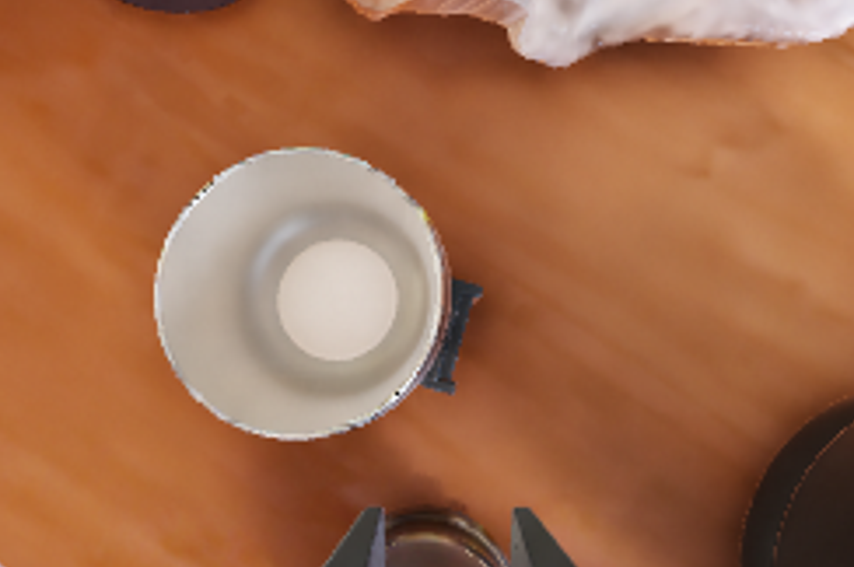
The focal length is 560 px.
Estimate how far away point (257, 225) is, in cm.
17.7
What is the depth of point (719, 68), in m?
0.21
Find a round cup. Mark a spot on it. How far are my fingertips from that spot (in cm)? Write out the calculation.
Where the fingertips would meet: at (447, 535), depth ≈ 10.1 cm
Round cup: at (316, 323), depth ≈ 18.8 cm
Ahead = object depth - fingertip depth = 18.8 - 10.1 = 8.7 cm
Right of the fingertips ≈ -4.0 cm
Down from the fingertips ≈ -2.8 cm
Straight-line distance = sqrt(ahead^2 + right^2 + down^2) = sqrt(8.7^2 + (-4.0)^2 + (-2.8)^2) = 10.0 cm
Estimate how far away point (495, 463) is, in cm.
19.3
